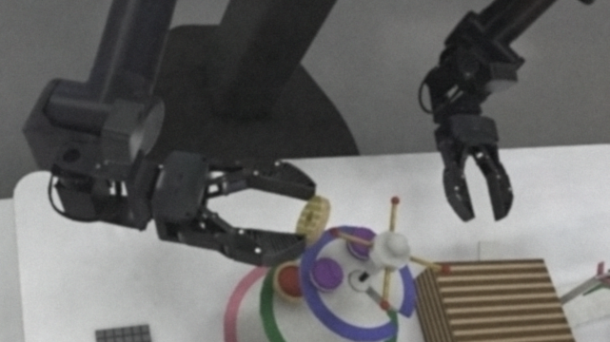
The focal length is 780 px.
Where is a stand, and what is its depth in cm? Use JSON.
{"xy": [395, 251], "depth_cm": 80.2}
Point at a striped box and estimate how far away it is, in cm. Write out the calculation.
Position in the image: (520, 317)
Opposite edges: (421, 332), (557, 293)
Apparent size = sqrt((557 - 421)^2 + (332 - 293)^2) = 141 px
Physical size ≈ 21.4 cm
Depth = focal length * physical size / apparent size = 780 * 21.4 / 141 = 118.4 cm
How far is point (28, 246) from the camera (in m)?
1.061
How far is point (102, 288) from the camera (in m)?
1.058
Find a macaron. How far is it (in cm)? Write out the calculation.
Position in the image: (328, 274)
Opposite edges: (314, 263), (337, 286)
Apparent size = sqrt((337 - 314)^2 + (286 - 263)^2) = 33 px
Physical size ≈ 3.6 cm
Depth = focal length * physical size / apparent size = 780 * 3.6 / 33 = 85.1 cm
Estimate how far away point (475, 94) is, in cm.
122.1
